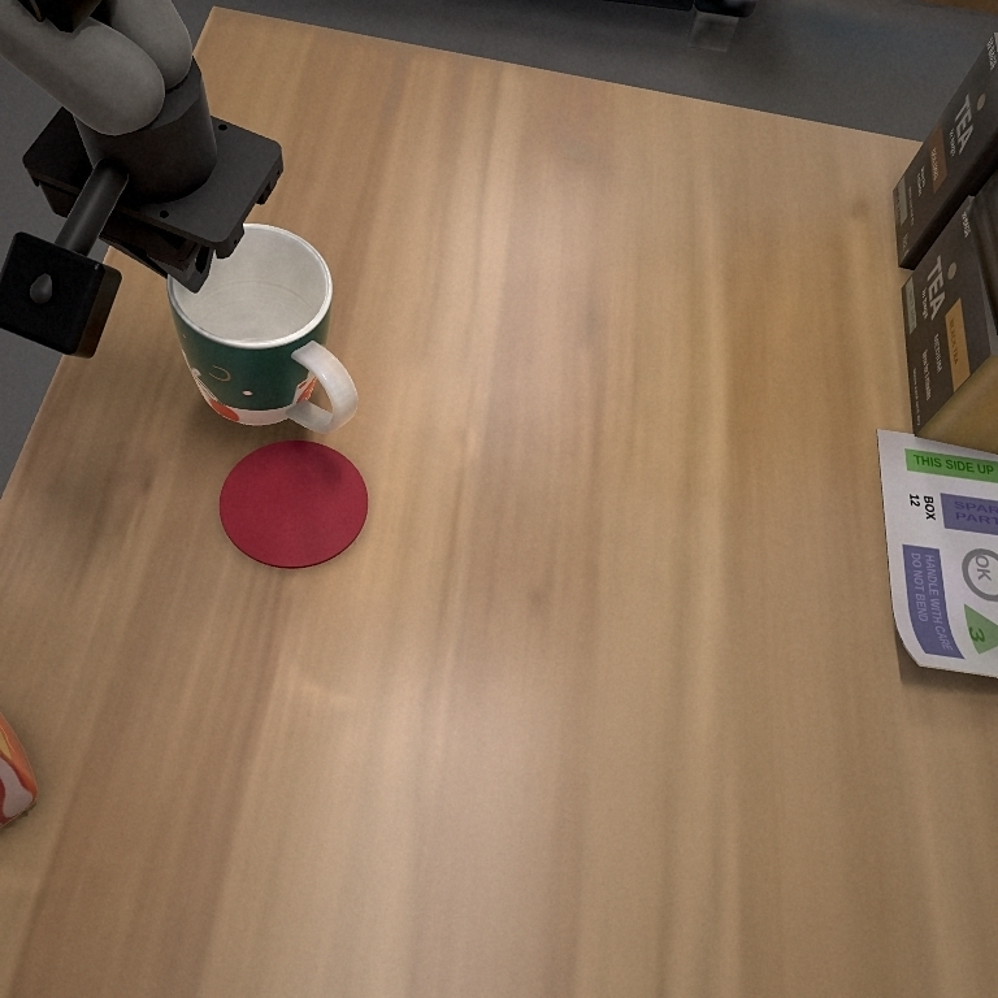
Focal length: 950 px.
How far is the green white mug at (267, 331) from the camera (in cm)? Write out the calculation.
Physical span ~ 8.3 cm
Edge pixels: (182, 351), (330, 318)
Span in the image = sqrt((330 - 182)**2 + (351 - 318)**2) = 152 px
Depth = focal length * physical span / span in the image = 950 * 8.3 / 152 = 51.9 cm
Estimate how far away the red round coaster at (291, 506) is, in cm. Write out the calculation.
Physical span ~ 8.7 cm
Edge pixels: (219, 504), (367, 504)
Span in the image = 367 - 219 = 148 px
Depth = focal length * physical span / span in the image = 950 * 8.7 / 148 = 55.8 cm
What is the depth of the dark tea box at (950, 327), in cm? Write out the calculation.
Physical span ~ 15.8 cm
Edge pixels: (942, 231), (960, 446)
Span in the image = sqrt((960 - 942)**2 + (446 - 231)**2) = 216 px
Depth = focal length * physical span / span in the image = 950 * 15.8 / 216 = 69.5 cm
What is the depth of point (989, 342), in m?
0.587
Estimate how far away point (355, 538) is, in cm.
56.4
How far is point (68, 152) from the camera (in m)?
0.438
